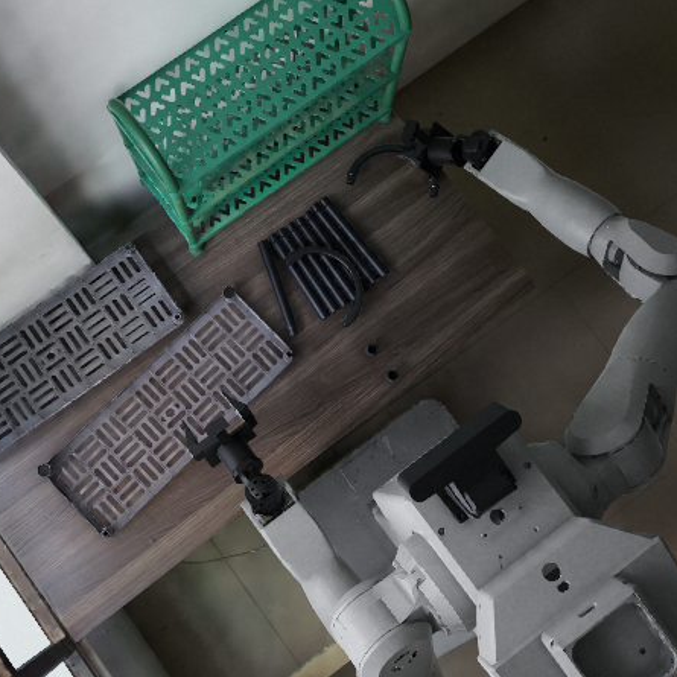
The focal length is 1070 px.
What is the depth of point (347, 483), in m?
2.695
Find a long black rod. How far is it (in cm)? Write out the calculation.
Location: (364, 250)
Edge pixels: (322, 198), (386, 275)
Size in pixels = sqrt((386 - 322)^2 + (275 - 198)^2) = 100 px
Actual size ≈ 21.1 cm
Depth = focal length * actual size / size in pixels = 1070 * 21.1 / 100 = 225.8 cm
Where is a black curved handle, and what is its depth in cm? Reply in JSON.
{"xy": [330, 253], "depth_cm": 222.7}
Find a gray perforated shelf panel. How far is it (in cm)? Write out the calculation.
Location: (177, 343)
Edge pixels: (73, 505), (263, 322)
Size in pixels = sqrt((263 - 73)^2 + (505 - 322)^2) = 264 px
Actual size ≈ 54.3 cm
Depth = focal length * actual size / size in pixels = 1070 * 54.3 / 264 = 220.1 cm
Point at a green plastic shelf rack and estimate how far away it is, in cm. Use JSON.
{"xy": [256, 139], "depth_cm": 186.1}
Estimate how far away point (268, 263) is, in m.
2.245
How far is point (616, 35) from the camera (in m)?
3.129
